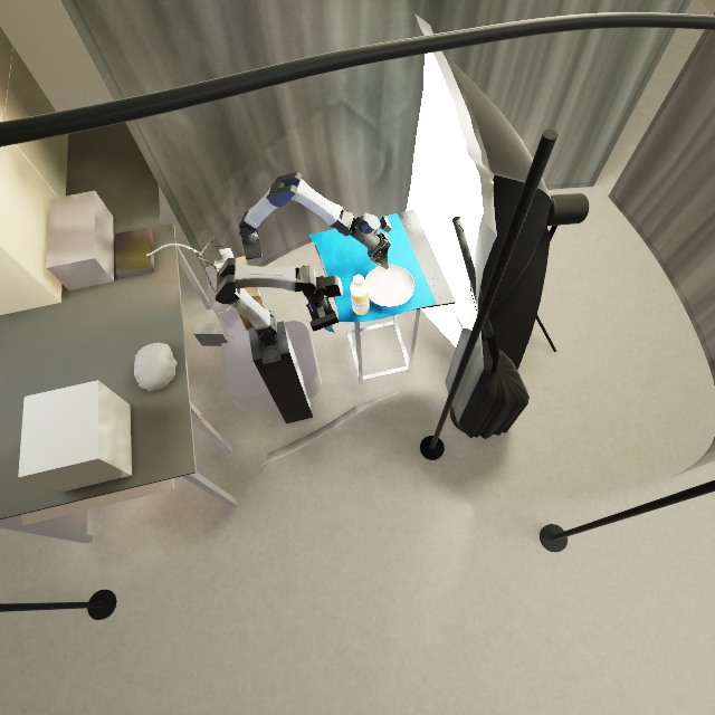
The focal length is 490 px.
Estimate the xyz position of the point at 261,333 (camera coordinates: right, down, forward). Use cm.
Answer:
(-34.0, -8.6, 173.1)

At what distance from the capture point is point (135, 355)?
1.824 metres

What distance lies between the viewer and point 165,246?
205.6 cm

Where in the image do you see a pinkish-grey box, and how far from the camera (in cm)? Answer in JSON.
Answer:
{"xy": [79, 216], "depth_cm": 200.3}

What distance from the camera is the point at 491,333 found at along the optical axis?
71.53 inches

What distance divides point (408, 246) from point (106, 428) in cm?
131.0

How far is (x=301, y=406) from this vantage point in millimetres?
2313

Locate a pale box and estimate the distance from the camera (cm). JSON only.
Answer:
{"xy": [84, 441], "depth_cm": 150.0}

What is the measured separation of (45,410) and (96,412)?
170mm

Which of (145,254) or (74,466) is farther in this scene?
(145,254)

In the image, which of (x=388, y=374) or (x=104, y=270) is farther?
(x=388, y=374)

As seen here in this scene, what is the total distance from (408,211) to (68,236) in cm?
139.8

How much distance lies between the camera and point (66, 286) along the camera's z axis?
6.582 feet

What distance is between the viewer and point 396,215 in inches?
82.22

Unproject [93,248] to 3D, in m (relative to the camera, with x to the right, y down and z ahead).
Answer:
(-1.047, -0.432, 1.925)

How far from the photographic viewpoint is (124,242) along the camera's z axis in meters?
2.090

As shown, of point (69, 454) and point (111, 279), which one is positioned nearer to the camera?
point (69, 454)

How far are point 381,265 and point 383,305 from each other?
0.545ft

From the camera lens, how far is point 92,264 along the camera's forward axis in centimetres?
192.9

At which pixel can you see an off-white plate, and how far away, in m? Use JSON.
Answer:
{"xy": [380, 286], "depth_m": 1.928}
